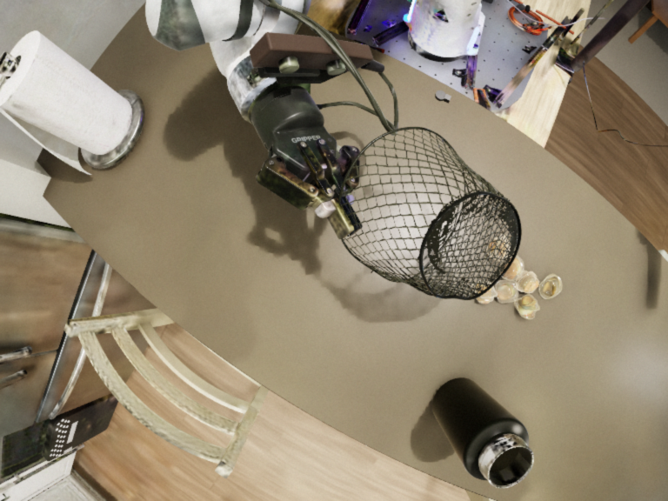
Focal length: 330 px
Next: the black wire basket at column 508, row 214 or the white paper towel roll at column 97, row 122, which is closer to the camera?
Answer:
The black wire basket is nearer the lens.
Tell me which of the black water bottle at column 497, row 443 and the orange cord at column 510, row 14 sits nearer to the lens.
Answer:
The black water bottle sits closer.
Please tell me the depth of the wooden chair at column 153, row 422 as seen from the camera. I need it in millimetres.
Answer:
Approximately 527 millimeters.
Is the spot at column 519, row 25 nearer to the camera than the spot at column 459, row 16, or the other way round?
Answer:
That would be the spot at column 459, row 16.
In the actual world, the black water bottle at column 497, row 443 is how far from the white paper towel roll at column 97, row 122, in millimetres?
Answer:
Looks like 784 millimeters.
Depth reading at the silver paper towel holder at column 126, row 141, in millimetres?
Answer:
Somewhere near 555 millimeters.
